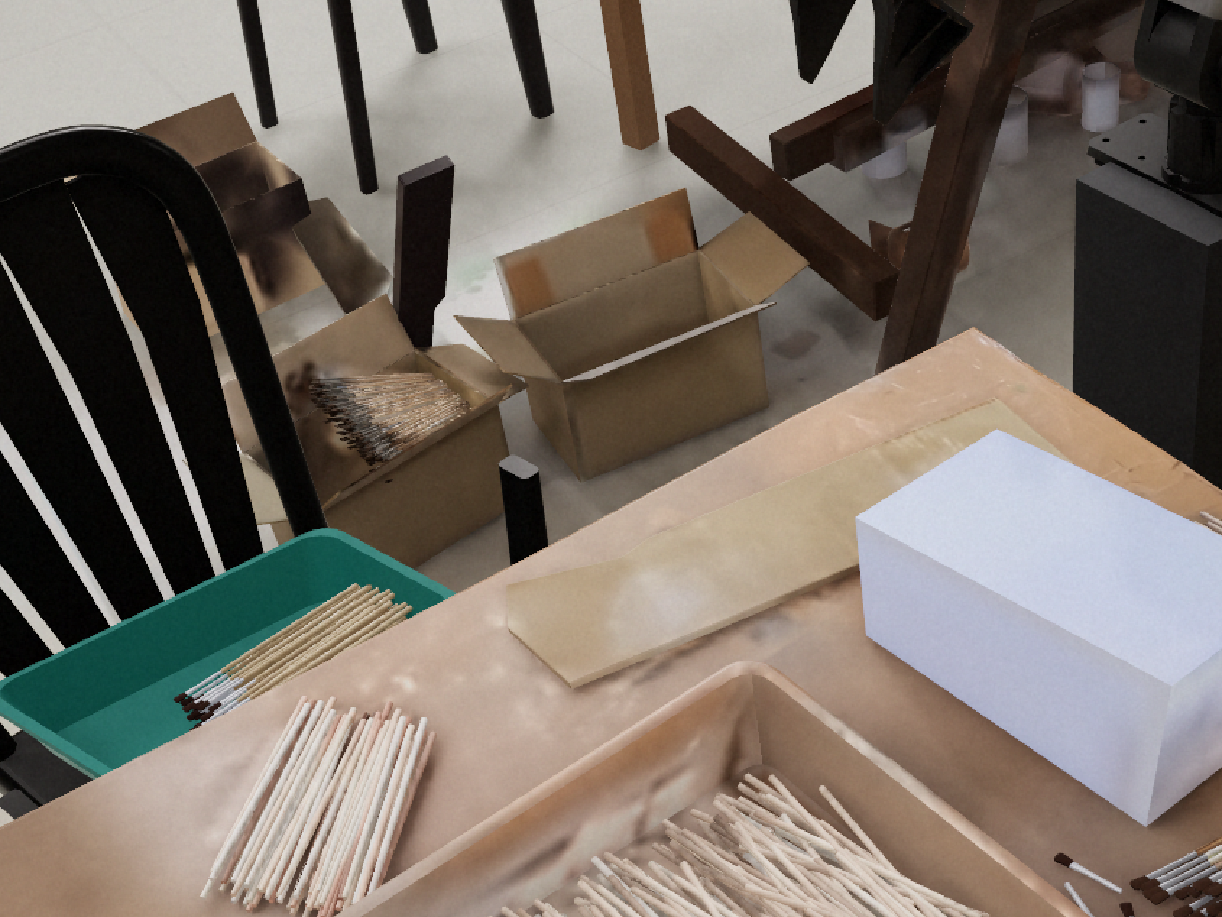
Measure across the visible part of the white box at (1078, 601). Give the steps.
Actual span ≈ 15.1 cm
Edges: (995, 724), (1148, 500)
Span in the image = √((1148 − 995)² + (724 − 500)²) = 271 px
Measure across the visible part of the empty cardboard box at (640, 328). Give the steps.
Actual span ≈ 40.7 cm
Edges: (522, 376), (809, 261)
Span in the image = √((809 − 522)² + (376 − 261)²) = 309 px
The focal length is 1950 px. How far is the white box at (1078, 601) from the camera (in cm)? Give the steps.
Depth = focal length × actual span ÷ span in the image = 1950 × 15.1 ÷ 271 = 108.7 cm
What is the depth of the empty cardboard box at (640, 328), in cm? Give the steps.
Depth = focal length × actual span ÷ span in the image = 1950 × 40.7 ÷ 309 = 256.8 cm
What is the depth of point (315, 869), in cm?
108.1
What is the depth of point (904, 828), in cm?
101.2
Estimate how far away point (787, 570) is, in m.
1.222
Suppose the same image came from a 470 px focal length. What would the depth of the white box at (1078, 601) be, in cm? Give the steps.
Depth = focal length × actual span ÷ span in the image = 470 × 15.1 ÷ 271 = 26.2 cm
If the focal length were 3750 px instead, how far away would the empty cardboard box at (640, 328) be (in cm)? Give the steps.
Depth = focal length × actual span ÷ span in the image = 3750 × 40.7 ÷ 309 = 493.9 cm
